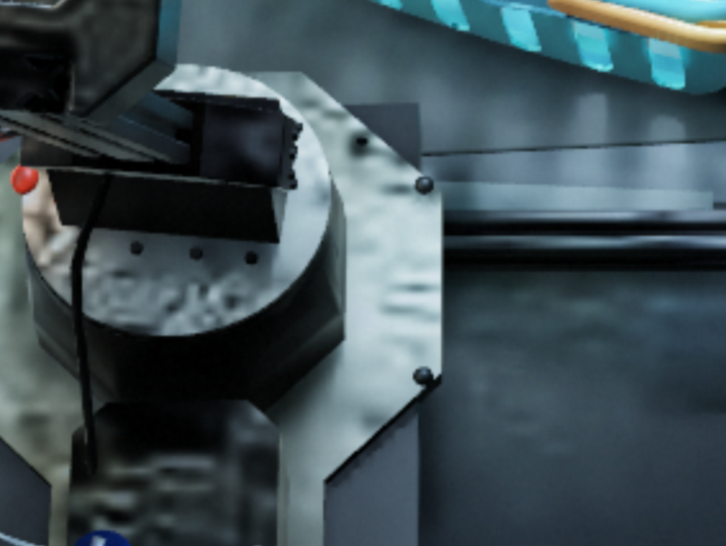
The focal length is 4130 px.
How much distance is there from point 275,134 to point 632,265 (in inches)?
9.29

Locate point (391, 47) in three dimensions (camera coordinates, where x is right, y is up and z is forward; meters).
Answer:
(0.012, 0.099, 1.803)

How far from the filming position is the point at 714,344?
1729mm

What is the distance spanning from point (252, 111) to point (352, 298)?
16.5cm

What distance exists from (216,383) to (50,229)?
0.090m

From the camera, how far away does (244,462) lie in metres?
1.617

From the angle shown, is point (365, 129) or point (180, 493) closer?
point (180, 493)

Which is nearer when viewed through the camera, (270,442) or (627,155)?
(270,442)

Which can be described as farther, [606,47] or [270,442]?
[606,47]

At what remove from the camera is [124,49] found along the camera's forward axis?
1.281 metres

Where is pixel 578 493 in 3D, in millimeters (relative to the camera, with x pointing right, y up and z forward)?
(89, -91, 1702)

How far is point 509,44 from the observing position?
1.792m

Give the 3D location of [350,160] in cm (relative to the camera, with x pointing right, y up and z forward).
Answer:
(-0.5, 4.7, 173.0)

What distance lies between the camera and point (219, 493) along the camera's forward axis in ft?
5.288

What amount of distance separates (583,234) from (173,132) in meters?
0.266

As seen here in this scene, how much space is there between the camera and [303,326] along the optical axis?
1.651m

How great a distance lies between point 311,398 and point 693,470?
162 mm

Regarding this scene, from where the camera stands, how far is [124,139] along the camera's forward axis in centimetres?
140.4

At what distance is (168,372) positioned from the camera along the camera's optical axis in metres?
1.637

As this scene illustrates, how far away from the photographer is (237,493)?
5.286 ft

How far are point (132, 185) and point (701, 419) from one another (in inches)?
10.73
